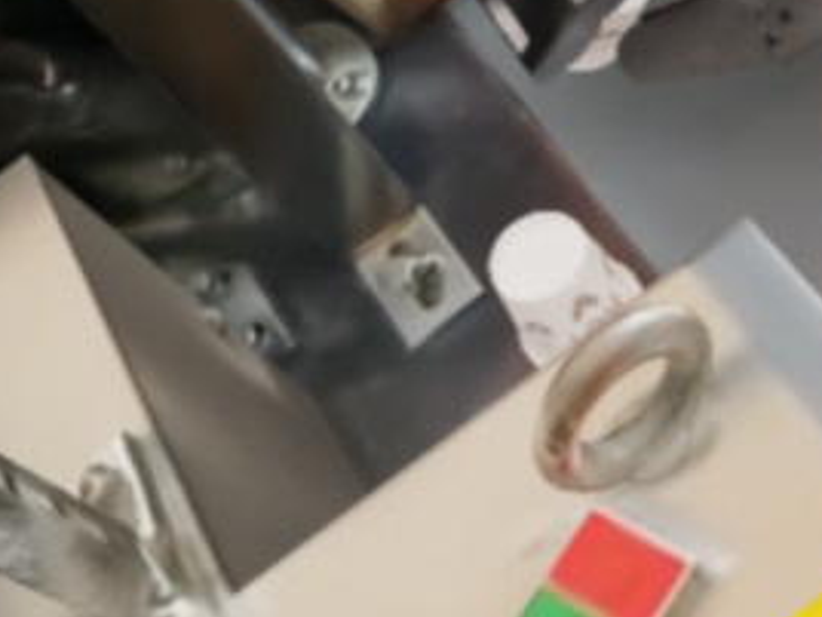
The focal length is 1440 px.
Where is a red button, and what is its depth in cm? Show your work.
Position in the image: (596, 569)
Endpoints: (595, 612), (632, 537)
Size in the image = √((632 − 595)² + (612 − 537)²) = 84 px
Real size ≈ 1.7 cm
Distance = focal length × real size / size in the image = 1440 × 1.7 / 84 = 29.1 cm
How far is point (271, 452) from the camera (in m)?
0.47
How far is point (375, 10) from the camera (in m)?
0.66
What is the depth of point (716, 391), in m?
0.33
